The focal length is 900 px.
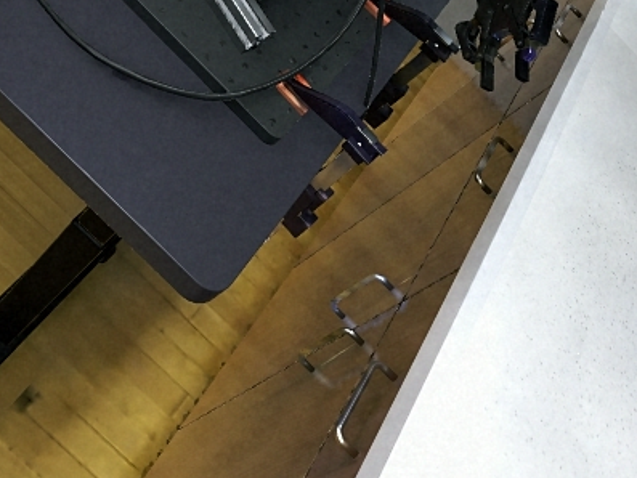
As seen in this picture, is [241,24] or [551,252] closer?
[241,24]

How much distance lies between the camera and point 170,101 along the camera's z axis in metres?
0.69

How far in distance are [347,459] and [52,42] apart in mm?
456

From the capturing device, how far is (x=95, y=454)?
4.782 feet

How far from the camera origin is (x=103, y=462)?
1.46 m

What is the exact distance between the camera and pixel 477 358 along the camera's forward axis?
80.2cm

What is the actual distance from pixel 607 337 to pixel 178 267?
0.50 meters

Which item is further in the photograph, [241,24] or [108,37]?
[241,24]

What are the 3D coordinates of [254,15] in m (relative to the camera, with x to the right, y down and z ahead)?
(-0.053, -0.185, 0.735)

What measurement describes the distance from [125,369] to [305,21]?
3.015ft

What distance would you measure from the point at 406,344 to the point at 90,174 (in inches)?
17.73

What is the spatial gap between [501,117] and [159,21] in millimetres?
808

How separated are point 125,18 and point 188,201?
161 mm

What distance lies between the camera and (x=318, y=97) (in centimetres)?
74.3

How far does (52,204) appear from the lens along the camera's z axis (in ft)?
5.28

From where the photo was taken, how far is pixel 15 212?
1.56m

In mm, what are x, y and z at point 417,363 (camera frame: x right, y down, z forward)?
(86, 108, 795)

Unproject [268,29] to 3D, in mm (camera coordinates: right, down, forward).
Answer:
(-41, -172, 731)

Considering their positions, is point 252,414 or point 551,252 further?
point 252,414

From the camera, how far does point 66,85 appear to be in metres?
0.63

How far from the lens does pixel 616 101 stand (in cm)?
117.7

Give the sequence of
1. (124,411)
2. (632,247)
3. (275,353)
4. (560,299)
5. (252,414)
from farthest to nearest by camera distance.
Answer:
1. (124,411)
2. (275,353)
3. (252,414)
4. (632,247)
5. (560,299)

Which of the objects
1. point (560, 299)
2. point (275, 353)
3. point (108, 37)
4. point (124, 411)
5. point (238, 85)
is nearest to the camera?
point (108, 37)
